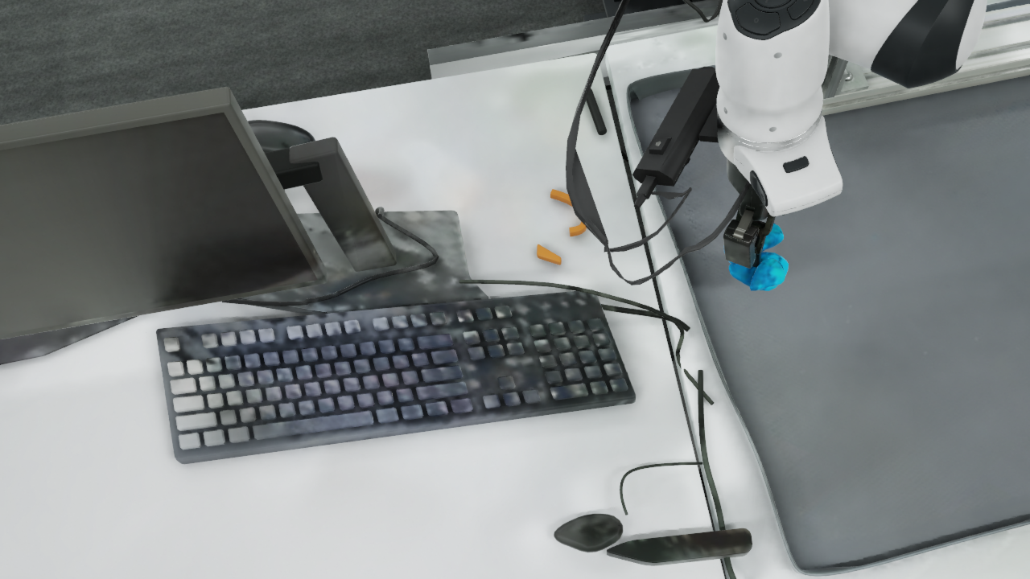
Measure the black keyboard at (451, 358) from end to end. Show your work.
Physical size ≈ 49.3 cm
Endpoints: (165, 397), (613, 336)
Apparent size = √((613 - 165)² + (397 - 336)²) = 452 px
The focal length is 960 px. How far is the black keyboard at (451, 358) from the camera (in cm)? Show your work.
Depth = focal length × physical size / apparent size = 960 × 49.3 / 452 = 104.7 cm
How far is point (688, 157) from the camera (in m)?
0.88
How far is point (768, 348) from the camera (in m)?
1.05
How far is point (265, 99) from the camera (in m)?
2.23
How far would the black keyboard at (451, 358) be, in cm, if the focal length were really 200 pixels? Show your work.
Depth = focal length × physical size / apparent size = 200 × 49.3 / 452 = 21.8 cm
